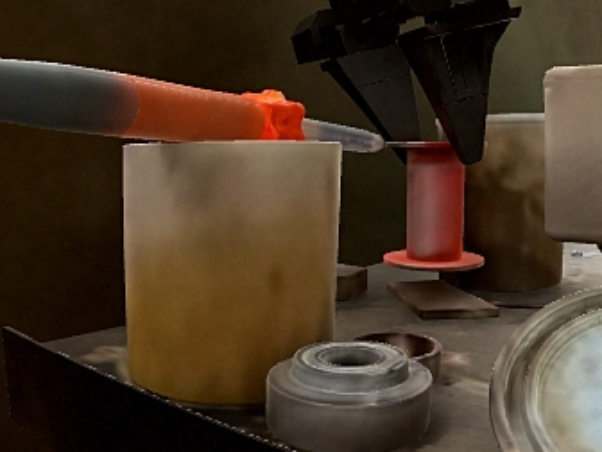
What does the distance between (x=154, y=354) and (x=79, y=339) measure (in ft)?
0.27

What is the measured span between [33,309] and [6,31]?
16.5cm

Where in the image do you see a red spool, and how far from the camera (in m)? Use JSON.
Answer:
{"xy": [441, 196], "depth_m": 0.327}

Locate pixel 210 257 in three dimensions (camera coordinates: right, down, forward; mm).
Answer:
(-28, 10, 196)

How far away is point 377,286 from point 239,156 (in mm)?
218

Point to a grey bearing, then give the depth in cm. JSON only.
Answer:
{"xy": [359, 381], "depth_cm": 17.1}

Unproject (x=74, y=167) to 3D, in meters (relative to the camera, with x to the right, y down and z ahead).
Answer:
(-0.137, -0.034, 0.368)

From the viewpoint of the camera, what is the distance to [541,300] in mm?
338

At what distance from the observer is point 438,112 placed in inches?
11.78

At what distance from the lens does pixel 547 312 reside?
16.3cm

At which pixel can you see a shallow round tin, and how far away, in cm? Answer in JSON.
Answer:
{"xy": [593, 373], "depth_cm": 14.4}

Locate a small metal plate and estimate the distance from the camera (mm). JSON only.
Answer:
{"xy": [421, 296], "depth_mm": 334}

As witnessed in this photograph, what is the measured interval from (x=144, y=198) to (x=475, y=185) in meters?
0.22

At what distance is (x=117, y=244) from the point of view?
394 millimetres

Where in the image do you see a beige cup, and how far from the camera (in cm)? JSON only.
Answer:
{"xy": [190, 296], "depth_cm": 19.8}

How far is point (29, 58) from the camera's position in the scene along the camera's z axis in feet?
1.11

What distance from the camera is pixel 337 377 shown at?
0.17 meters

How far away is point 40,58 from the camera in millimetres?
344

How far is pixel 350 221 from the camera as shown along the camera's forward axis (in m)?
0.56
